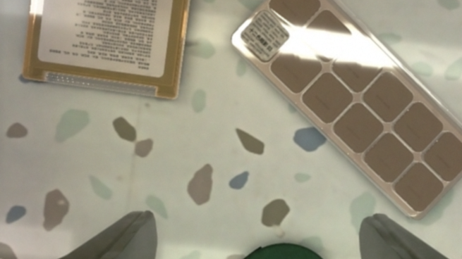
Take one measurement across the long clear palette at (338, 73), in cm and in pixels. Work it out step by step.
Real span ≈ 12.9 cm
Edge pixels: (263, 0), (454, 185)
Apparent span = √((454 - 263)² + (185 - 0)²) = 266 px
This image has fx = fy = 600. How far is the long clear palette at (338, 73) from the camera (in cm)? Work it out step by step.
Depth = focal length × real span / apparent span = 600 × 12.9 / 266 = 29.1 cm
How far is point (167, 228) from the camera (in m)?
0.30
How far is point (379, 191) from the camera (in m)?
0.30
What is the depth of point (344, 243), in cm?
30.5
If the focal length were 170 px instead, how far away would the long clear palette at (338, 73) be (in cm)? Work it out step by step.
Depth = focal length × real span / apparent span = 170 × 12.9 / 266 = 8.2 cm
